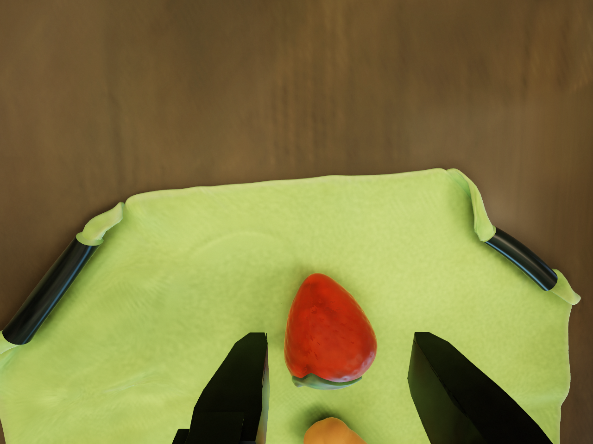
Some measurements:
[request] depth from camera for the spot at pixel 510,208
[reply] approximately 15.6 centimeters
[request] Can you tell me whether the spot at pixel 380,310 or the red toy strawberry at 322,347 is closer to the camera?
[reply] the red toy strawberry at 322,347
[request] The spot at pixel 510,208 to the red toy strawberry at 322,347, how far?
[reply] approximately 12.8 centimeters
[request] what is distance of the spot at pixel 230,308 to the camera
[reply] approximately 13.6 centimeters
[request] Work out how far the spot at pixel 176,61 is from the spot at pixel 187,337.
[reply] approximately 12.1 centimeters
[request] Give me the range from the camera to the spot at pixel 175,64.
[reply] approximately 12.0 centimeters
[request] depth from camera for the spot at pixel 187,337
[reply] approximately 13.4 centimeters
[request] which is nearer, the spot at pixel 511,150 or the spot at pixel 176,61
[reply] the spot at pixel 176,61
